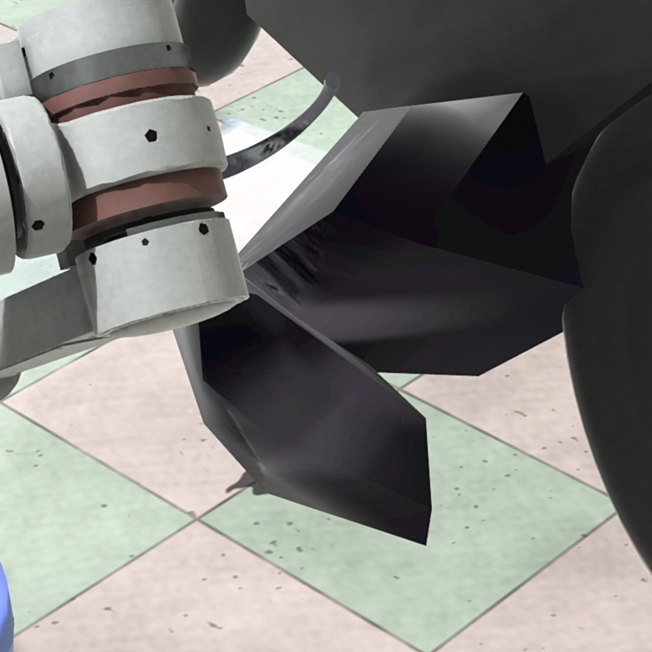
**Question:** If I'm looking through this camera, how far away is the surface at x=326, y=506? Answer in a sentence.
**Answer:** The depth is 1.97 meters.

**Question:** quick q: the surface at x=170, y=100 farther from cam than the surface at x=484, y=156? Reply YES or NO.
**Answer:** NO

**Question:** What depth does the camera see the surface at x=236, y=347 at? Tell me briefly.
**Answer:** About 1.85 meters from the camera.

**Question:** Between the surface at x=436, y=316 and the surface at x=1, y=51, which is at greater depth? Answer in a sentence.
**Answer:** My answer is the surface at x=436, y=316.

**Question:** Please give distance of the surface at x=436, y=316 from the surface at x=236, y=347. Tell me briefly.
**Answer:** ~0.23 meters

